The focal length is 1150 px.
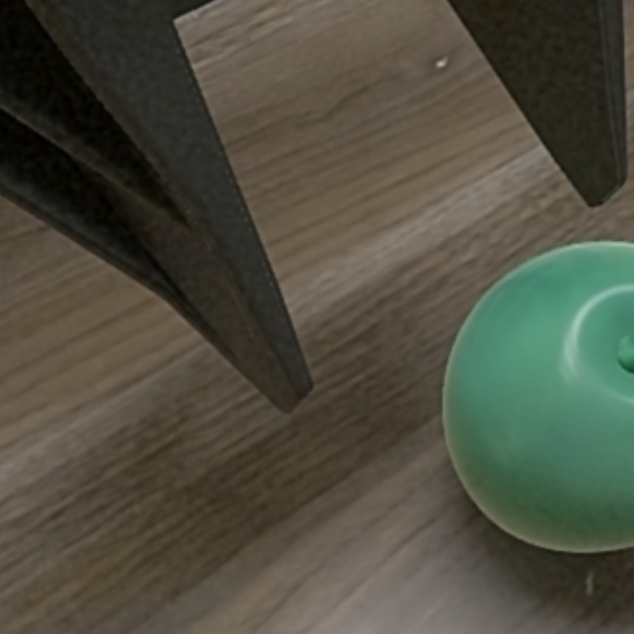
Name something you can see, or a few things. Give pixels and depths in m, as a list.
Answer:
- green toy apple [540, 404]: 0.226 m

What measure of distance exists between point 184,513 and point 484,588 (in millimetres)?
78

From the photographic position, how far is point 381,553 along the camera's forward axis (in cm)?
28.5

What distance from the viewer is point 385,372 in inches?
12.35

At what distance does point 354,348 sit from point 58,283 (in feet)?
0.276

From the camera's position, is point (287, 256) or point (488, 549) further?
point (287, 256)

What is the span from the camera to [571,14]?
0.206m

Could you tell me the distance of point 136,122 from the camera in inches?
6.12

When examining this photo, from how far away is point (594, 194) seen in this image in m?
0.223

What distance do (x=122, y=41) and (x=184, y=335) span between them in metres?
0.176

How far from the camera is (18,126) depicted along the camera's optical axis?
7.77 inches

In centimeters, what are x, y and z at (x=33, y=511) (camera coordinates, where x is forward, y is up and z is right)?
(29.6, -4.9, -7.0)

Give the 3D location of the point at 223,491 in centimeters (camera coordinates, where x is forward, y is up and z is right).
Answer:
(29.7, -4.5, -2.4)

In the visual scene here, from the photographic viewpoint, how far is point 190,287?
0.190 m

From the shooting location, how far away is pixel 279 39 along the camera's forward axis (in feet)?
1.253

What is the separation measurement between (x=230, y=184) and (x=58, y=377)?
0.165 metres
